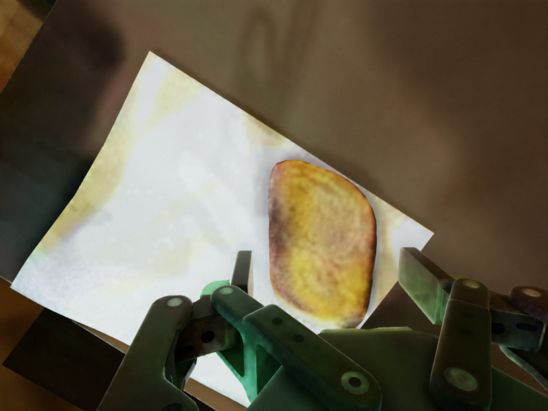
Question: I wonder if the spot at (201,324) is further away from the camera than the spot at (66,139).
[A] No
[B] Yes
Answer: [A] No

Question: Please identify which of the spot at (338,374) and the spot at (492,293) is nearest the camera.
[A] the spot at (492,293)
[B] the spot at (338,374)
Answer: [B] the spot at (338,374)

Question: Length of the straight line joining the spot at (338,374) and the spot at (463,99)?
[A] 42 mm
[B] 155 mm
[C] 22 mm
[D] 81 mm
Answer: [B] 155 mm

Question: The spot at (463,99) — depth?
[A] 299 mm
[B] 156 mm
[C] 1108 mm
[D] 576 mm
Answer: [B] 156 mm

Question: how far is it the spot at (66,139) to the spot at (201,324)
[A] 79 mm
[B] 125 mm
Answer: [B] 125 mm

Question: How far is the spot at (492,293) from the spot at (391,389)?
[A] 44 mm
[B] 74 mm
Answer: [B] 74 mm

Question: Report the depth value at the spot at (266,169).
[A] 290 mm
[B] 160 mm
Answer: [B] 160 mm

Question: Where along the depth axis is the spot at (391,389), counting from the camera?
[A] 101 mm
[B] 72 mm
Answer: [B] 72 mm

